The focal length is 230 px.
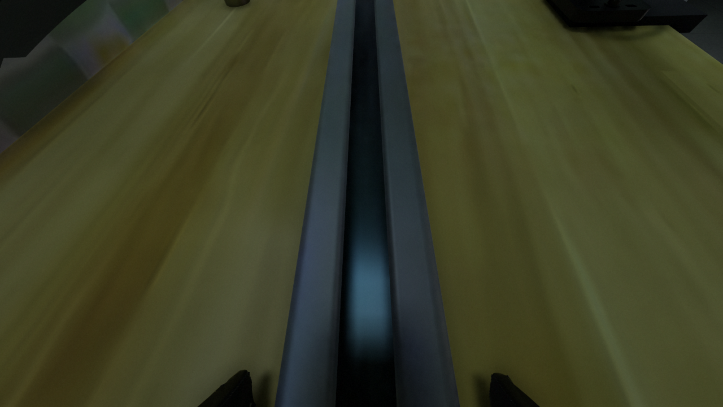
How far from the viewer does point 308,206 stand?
0.10 metres

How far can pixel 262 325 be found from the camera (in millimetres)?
112

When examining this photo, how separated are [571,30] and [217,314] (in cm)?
41.1

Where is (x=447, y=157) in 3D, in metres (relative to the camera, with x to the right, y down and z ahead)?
(0.062, -0.033, 0.162)

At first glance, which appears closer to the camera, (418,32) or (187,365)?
(187,365)

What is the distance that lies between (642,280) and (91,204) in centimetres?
33.4

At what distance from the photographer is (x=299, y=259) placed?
0.283ft

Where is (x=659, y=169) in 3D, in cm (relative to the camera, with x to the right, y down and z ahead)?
(19.6, -2.2, 14.8)

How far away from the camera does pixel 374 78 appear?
0.703 ft

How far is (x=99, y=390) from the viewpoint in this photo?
0.333ft

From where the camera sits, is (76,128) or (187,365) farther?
(76,128)

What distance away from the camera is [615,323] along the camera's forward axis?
10.5 cm

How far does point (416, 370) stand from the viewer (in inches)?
2.61

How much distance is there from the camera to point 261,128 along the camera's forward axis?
188 mm

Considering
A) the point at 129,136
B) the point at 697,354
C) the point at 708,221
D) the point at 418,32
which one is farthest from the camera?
the point at 418,32

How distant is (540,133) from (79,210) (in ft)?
1.09

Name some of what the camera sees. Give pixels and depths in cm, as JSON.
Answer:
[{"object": "metal rail", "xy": [366, 312], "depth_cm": 11.1}]

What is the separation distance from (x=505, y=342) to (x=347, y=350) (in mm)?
73
